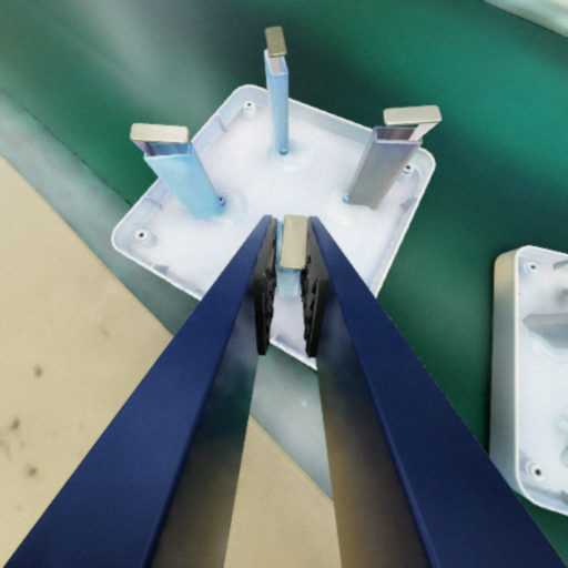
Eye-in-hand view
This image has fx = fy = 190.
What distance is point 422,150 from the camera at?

11.8 centimeters

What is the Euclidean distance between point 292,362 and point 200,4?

38.2 centimeters

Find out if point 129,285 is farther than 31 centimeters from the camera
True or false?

False

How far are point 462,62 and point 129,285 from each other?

36.0 centimeters

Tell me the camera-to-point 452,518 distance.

1.2 centimeters

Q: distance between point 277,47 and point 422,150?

9.5 centimeters

